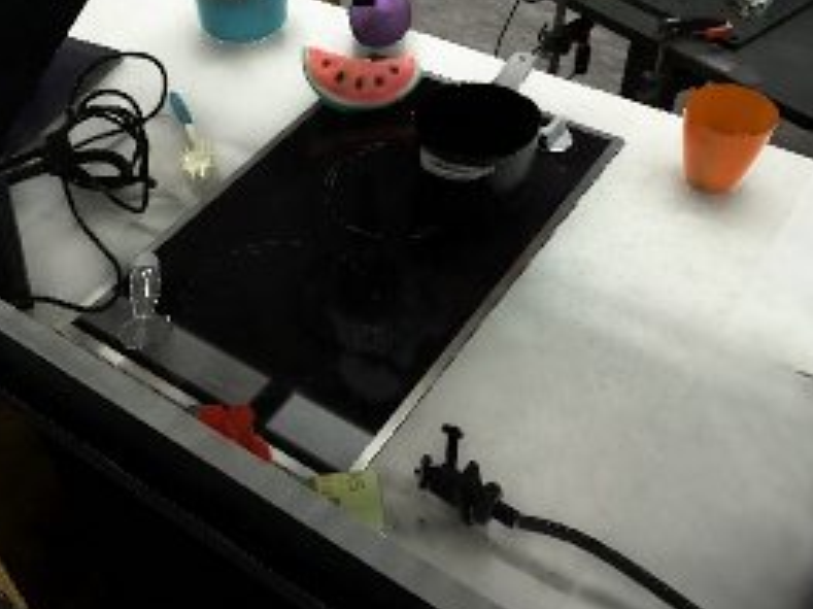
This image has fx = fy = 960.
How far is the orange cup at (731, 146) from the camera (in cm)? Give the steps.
True size ~ 9.9 cm
Edges: (731, 83), (731, 191)
Size in the image = 191 - 83 = 108 px
Distance from the camera = focal length * true size / size in the image = 960 * 9.9 / 108 = 88.0 cm
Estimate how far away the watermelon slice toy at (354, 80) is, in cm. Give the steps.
True size ~ 11.1 cm
Edges: (306, 76), (414, 86)
Size in the image = sqrt((414 - 306)**2 + (86 - 76)**2) = 108 px
Distance from the camera = focal length * true size / size in the image = 960 * 11.1 / 108 = 98.7 cm
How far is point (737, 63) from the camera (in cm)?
125.1
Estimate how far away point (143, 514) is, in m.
1.045
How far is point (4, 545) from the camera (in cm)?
129.1
